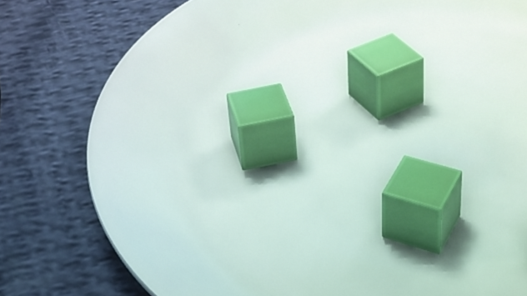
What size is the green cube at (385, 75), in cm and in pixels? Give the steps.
Physical size ≈ 2.7 cm
Endpoints: (372, 40), (399, 111)
Apparent size = sqrt((399 - 372)^2 + (111 - 40)^2) = 76 px
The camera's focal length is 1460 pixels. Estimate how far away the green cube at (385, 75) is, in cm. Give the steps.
Depth = focal length * physical size / apparent size = 1460 * 2.7 / 76 = 51.9 cm
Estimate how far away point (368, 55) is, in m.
0.53
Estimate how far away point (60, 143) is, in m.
0.54
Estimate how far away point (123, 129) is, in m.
0.52
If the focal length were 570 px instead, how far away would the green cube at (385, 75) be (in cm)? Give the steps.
Depth = focal length * physical size / apparent size = 570 * 2.7 / 76 = 20.2 cm
